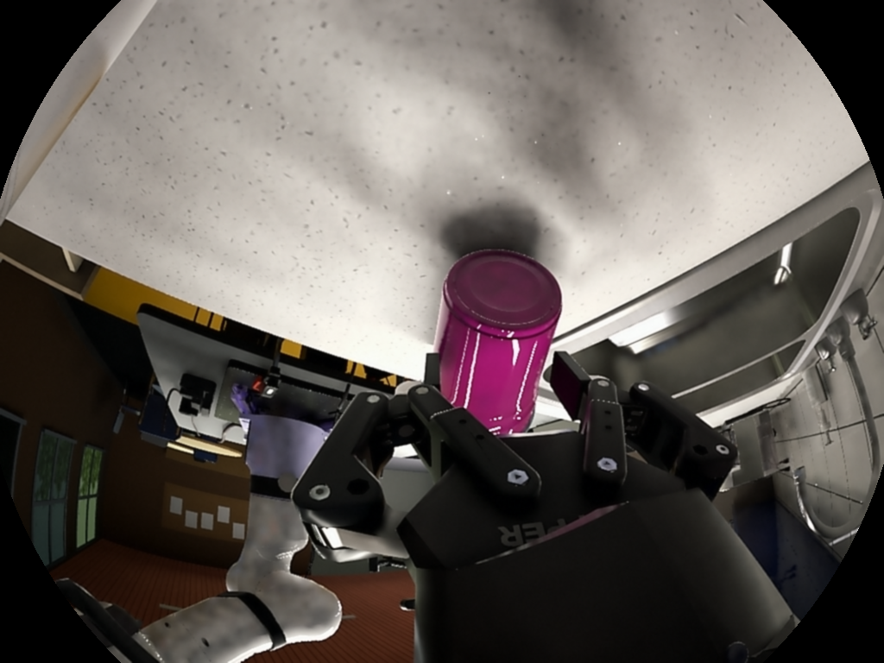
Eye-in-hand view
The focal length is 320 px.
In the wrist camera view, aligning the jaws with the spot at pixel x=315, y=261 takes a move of 10.1 cm to the left and 5.6 cm up.
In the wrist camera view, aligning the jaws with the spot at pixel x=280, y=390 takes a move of 27.6 cm to the left and 16.2 cm down.
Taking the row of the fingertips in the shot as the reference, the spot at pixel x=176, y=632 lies below it.
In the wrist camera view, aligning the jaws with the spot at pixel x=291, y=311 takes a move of 13.7 cm to the left and 1.7 cm up.
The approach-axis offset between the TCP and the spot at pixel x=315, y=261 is 2.1 cm.
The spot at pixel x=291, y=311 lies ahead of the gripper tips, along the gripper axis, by 5.3 cm.
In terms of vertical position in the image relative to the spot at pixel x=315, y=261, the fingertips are further down.
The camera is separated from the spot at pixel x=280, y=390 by 44.7 cm.
